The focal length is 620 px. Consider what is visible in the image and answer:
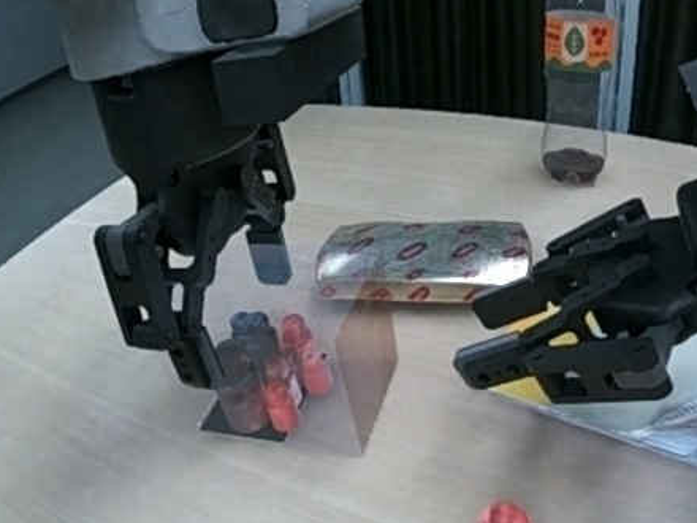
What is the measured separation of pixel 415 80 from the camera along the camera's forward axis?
1.106m

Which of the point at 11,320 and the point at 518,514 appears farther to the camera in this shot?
the point at 11,320

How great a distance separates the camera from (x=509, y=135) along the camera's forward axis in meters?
0.679

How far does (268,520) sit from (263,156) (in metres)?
0.200

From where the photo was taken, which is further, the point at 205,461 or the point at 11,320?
the point at 11,320

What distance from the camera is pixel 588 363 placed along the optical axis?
0.729 ft

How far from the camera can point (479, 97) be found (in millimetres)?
1062

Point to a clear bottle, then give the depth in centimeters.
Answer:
(574, 59), 48.6 centimeters

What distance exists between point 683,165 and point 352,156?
35.7cm

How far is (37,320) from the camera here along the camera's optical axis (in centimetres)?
51.2

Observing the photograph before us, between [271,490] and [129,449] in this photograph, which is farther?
[129,449]

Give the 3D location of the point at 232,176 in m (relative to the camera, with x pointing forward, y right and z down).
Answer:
(0.304, -0.058, -0.043)

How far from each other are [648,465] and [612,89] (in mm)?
818

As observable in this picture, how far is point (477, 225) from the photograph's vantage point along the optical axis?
45.1cm

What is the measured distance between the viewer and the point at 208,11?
0.700ft

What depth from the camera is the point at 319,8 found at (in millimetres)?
212

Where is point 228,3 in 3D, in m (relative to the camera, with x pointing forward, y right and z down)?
(0.212, -0.046, -0.094)

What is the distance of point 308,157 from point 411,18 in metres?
0.491
